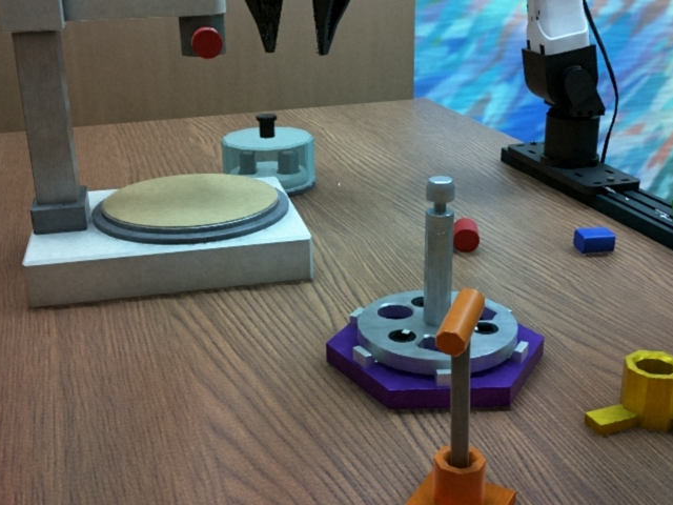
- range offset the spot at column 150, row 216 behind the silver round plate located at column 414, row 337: 17.8 cm.
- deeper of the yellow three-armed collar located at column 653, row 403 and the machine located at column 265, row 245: The machine.
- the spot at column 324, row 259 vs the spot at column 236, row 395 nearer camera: The spot at column 236, row 395.
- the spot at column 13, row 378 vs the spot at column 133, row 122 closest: The spot at column 13, row 378.
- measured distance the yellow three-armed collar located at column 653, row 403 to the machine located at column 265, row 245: 35.7 cm.
